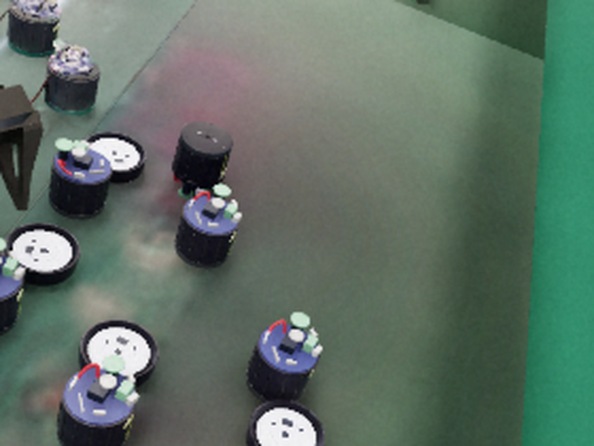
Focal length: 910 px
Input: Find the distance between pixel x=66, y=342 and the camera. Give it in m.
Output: 0.806 meters.
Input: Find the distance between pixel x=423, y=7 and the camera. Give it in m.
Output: 1.520 meters.
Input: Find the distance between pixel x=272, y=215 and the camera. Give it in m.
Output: 1.013 meters.
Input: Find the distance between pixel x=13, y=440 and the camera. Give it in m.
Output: 0.721 meters.
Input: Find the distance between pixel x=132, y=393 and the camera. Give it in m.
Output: 0.713 meters.
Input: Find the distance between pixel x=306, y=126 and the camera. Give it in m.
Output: 1.162 meters.
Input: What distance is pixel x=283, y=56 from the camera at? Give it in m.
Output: 1.273 meters.
